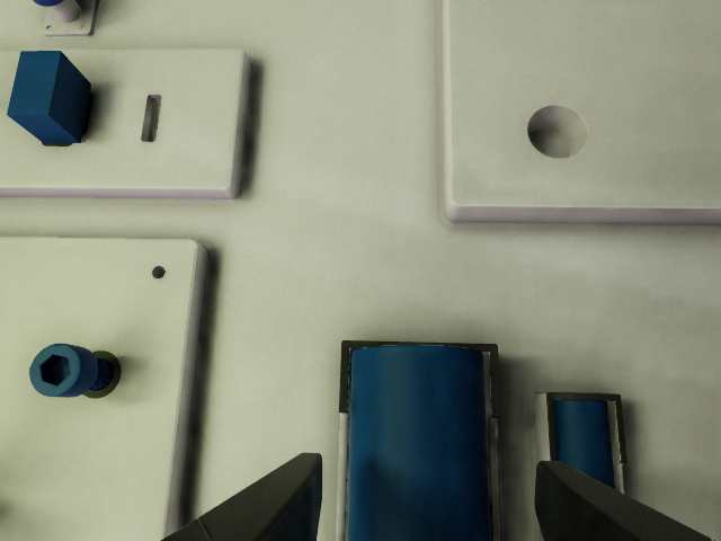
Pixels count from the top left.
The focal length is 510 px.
the large blue cylinder at pixel (427, 422) z distance from camera - 109 millimeters
the large blue cylinder at pixel (427, 422) → the spot at (569, 355) length - 57 millimeters
the spot at (569, 250) z-depth - 152 millimeters
the spot at (569, 355) observed depth - 144 millimeters
